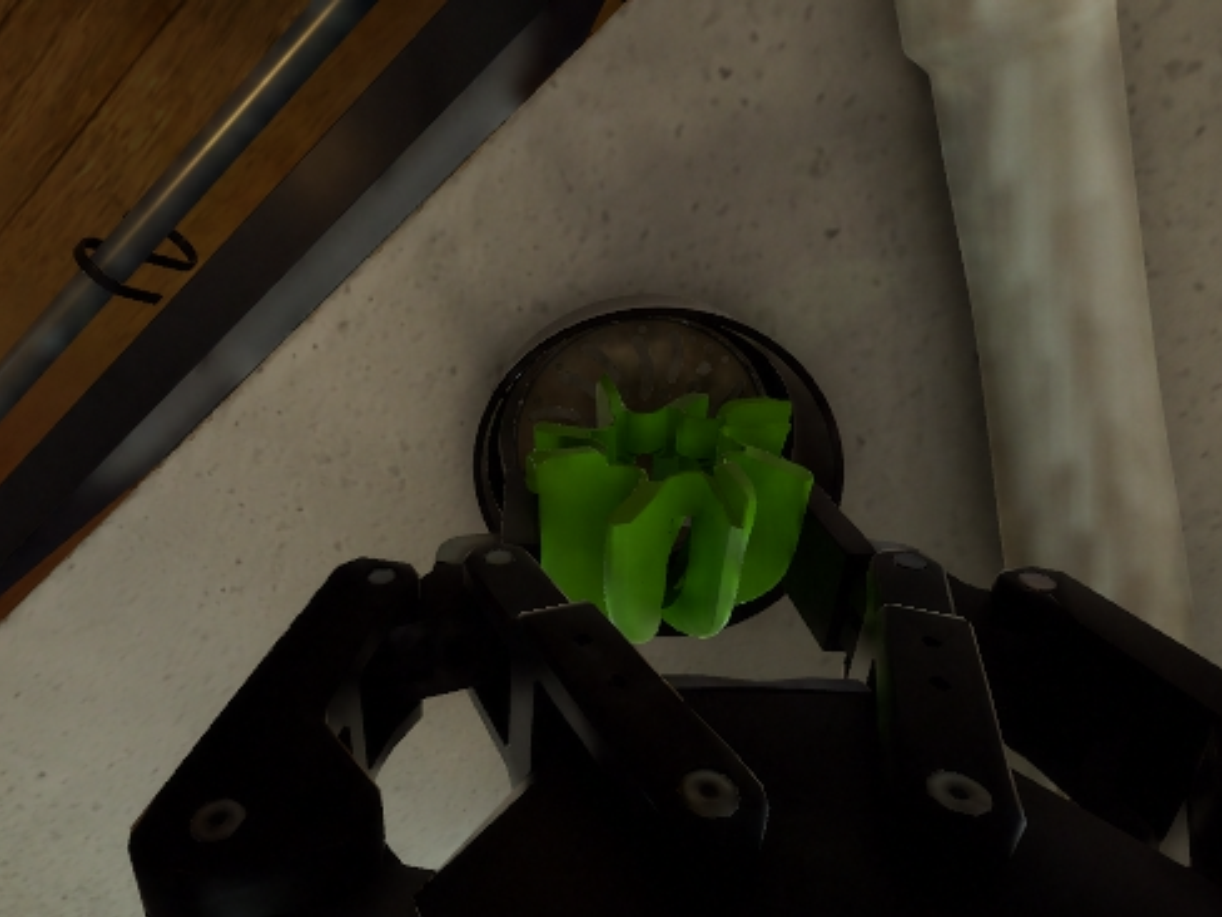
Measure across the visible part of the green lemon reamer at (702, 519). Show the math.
Real size ~ 5.4 cm
Endpoints: (538, 497), (798, 533)
Size in the image = sqrt((798 - 538)**2 + (533 - 497)**2) = 262 px
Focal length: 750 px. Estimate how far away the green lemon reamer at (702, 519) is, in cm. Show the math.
Distance from the camera = focal length * real size / size in the image = 750 * 5.4 / 262 = 15.5 cm
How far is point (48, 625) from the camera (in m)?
0.238
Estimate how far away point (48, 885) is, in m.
0.287
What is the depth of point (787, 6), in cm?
17.1
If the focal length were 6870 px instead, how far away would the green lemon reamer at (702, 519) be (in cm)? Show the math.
Distance from the camera = focal length * real size / size in the image = 6870 * 5.4 / 262 = 141.6 cm
